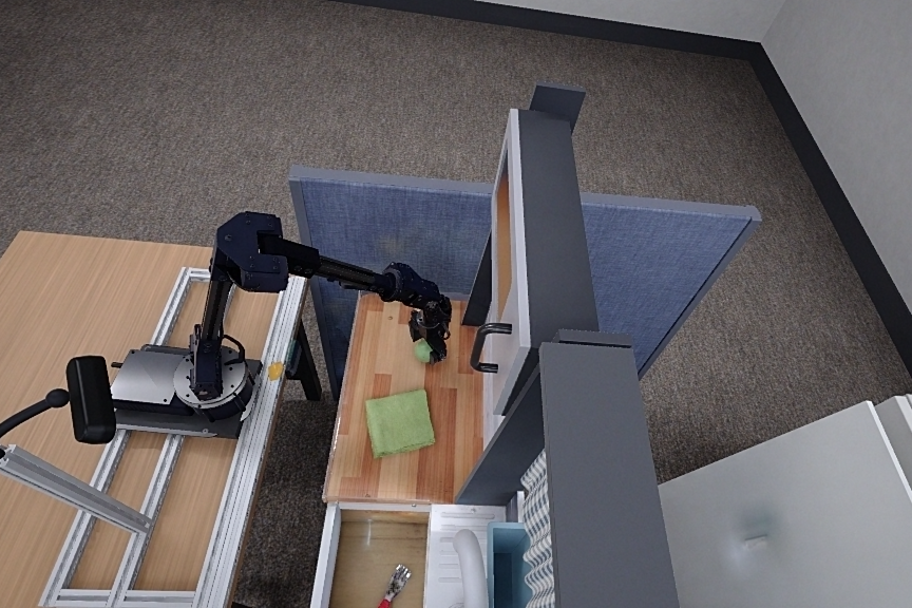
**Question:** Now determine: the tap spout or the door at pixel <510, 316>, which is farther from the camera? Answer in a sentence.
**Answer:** Of the tap spout and the door at pixel <510, 316>, the more distant from the viewpoint is the tap spout.

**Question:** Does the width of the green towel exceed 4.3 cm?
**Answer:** yes

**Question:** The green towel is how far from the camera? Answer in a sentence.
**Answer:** In this image, the depth of the green towel is roughly 87.1 cm.

